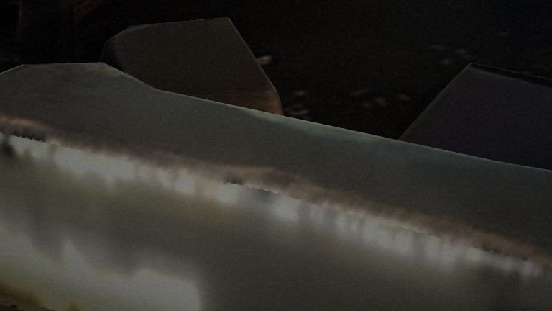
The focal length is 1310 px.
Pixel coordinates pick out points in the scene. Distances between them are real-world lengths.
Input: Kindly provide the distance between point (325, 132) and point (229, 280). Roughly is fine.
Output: Around 4 cm.
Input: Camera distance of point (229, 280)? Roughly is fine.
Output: Maybe 28 cm.
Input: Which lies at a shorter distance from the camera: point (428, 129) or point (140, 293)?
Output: Point (140, 293) sits closer.
